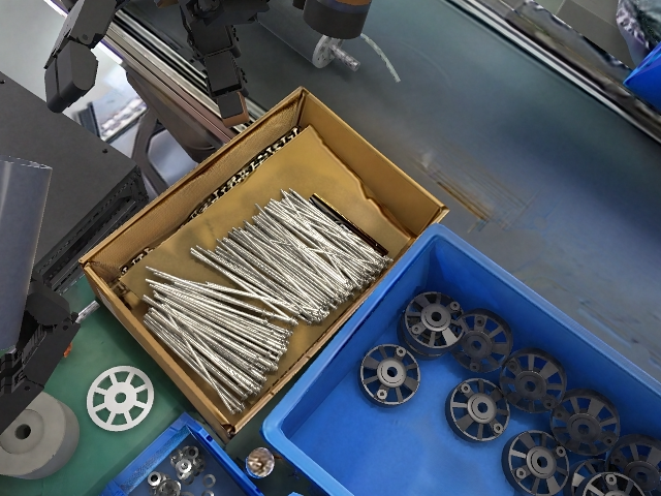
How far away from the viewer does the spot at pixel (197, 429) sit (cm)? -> About 61.9 centimeters.
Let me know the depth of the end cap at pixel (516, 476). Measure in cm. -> About 67.6 centimeters.
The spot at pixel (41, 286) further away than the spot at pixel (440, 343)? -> No.
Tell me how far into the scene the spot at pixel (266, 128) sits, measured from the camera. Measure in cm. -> About 77.8 centimeters.
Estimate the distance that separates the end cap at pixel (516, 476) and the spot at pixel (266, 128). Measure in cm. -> About 52.3 centimeters.
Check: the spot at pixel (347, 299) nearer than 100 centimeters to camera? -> Yes.
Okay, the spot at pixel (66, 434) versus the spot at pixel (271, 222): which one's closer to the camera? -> The spot at pixel (66, 434).
